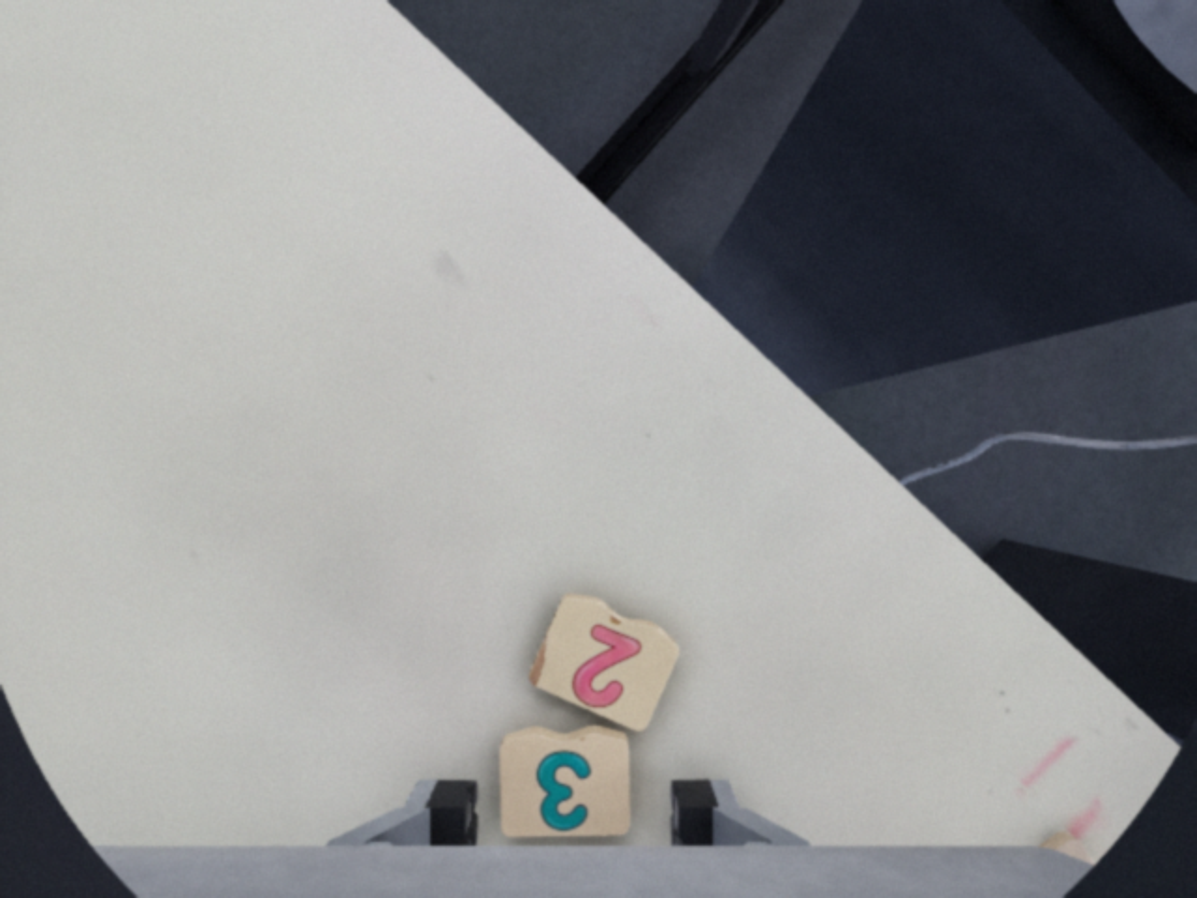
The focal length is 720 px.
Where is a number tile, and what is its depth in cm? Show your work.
Position in the image: (556, 796)
Edge pixels: (499, 781), (627, 781)
Apparent size = 627 - 499 = 128 px
Real size: about 3.5 cm
Distance = focal length * real size / apparent size = 720 * 3.5 / 128 = 19.7 cm
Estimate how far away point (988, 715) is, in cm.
20.5
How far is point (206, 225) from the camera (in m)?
0.20
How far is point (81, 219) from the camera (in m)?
0.20
